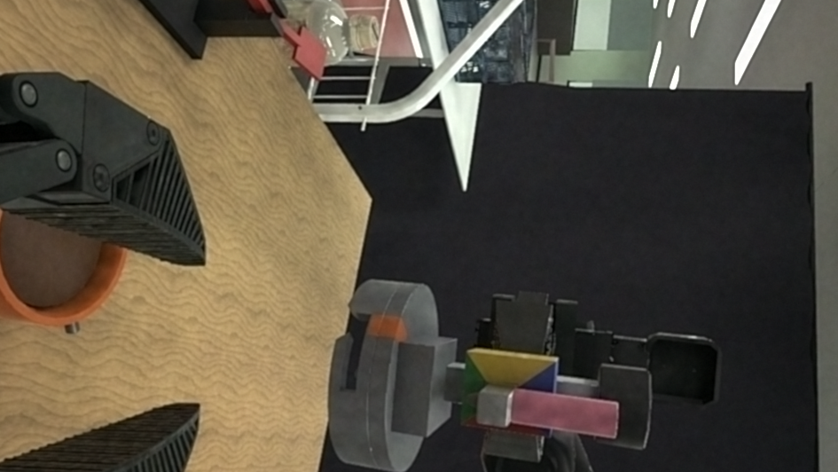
Q1. Please find the distance between point (x=246, y=137) and the gripper's fingertips. No need to be exact. Reply in plain English.
A1. Measured from the fingertips, point (x=246, y=137) is 13 inches away.

Q2. How far would my fingertips travel in a straight line to get to point (x=248, y=144)? No need to be exact. Reply in plain English.
A2. Point (x=248, y=144) lies roughly 13 inches from the fingertips.

Q3. Report fingertip-to-point (x=302, y=214) range. No need to be exact. Reply in plain English.
A3. Point (x=302, y=214) is located 17 inches from the end effector's fingertips.

